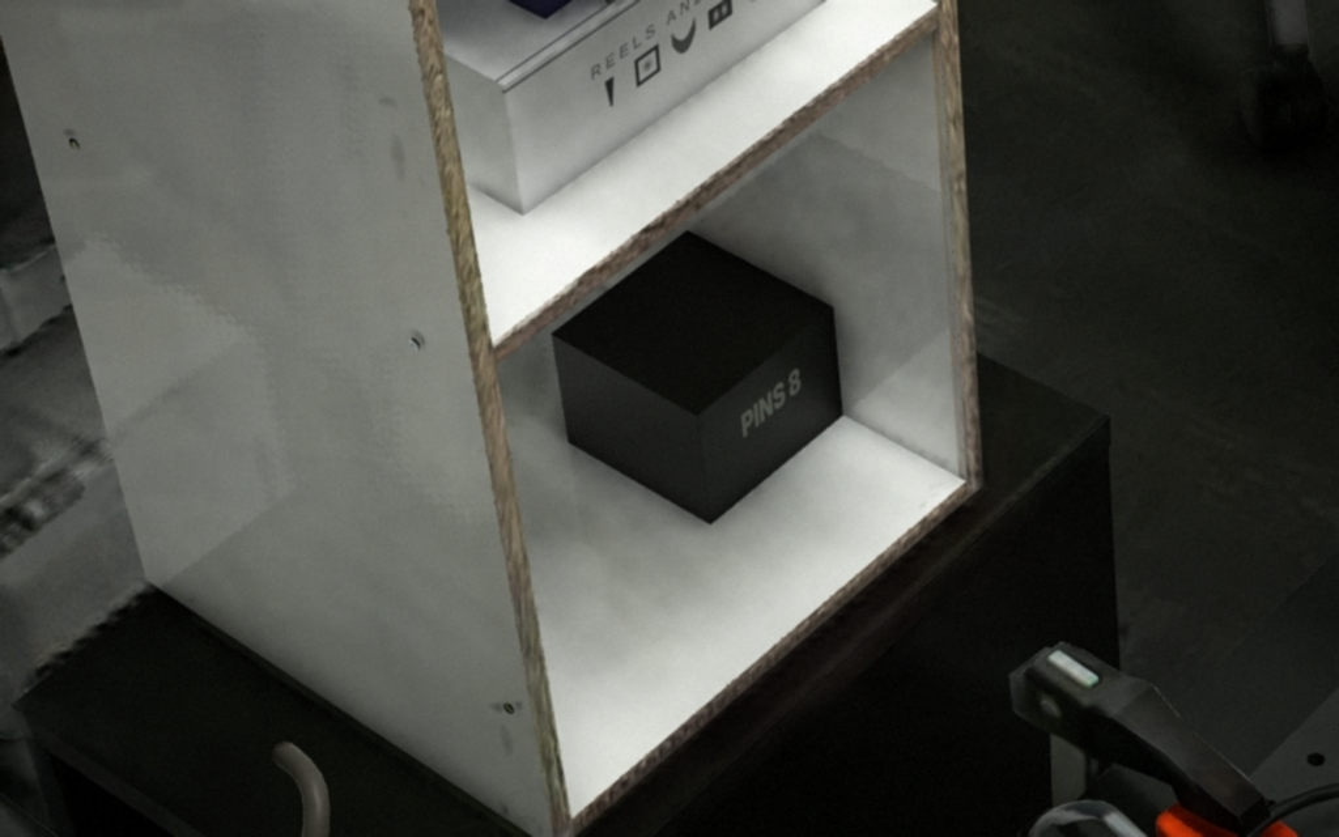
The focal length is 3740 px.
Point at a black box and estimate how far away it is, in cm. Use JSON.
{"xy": [619, 442], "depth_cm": 189.7}
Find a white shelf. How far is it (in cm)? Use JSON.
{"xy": [315, 348], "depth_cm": 162.9}
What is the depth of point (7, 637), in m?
2.439
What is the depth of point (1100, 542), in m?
1.982
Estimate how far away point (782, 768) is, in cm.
182.0
